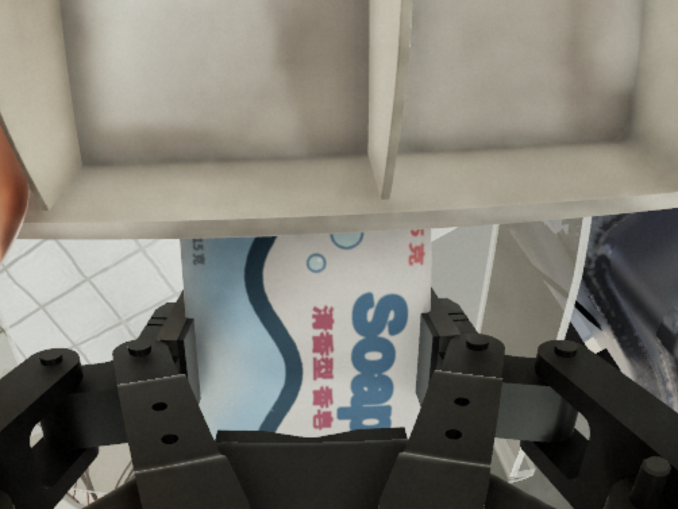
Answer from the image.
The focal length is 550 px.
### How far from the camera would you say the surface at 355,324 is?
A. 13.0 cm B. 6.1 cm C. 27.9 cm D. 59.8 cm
A

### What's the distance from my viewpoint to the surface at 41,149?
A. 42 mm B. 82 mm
B

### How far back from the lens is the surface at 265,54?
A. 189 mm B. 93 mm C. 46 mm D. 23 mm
B

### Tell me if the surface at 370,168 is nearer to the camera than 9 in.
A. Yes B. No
A

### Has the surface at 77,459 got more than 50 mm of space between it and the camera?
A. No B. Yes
B

